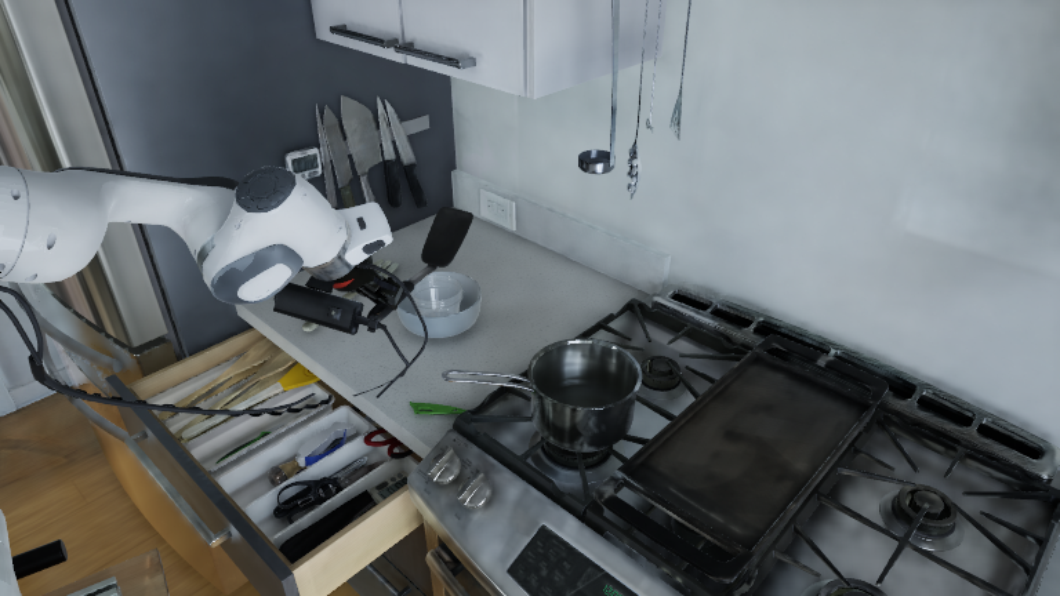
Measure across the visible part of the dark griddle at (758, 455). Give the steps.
True span ≈ 22.6 cm
Edge pixels: (693, 402), (807, 495)
Span in the image = √((807 − 693)² + (495 − 402)²) = 147 px
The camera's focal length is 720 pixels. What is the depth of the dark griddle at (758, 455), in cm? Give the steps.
Depth = focal length × true span / span in the image = 720 × 22.6 / 147 = 110.7 cm
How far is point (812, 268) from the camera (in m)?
1.29
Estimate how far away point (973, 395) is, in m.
1.18
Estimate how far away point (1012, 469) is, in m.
1.07
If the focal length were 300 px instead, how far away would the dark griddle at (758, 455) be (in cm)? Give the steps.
Depth = focal length × true span / span in the image = 300 × 22.6 / 147 = 46.1 cm
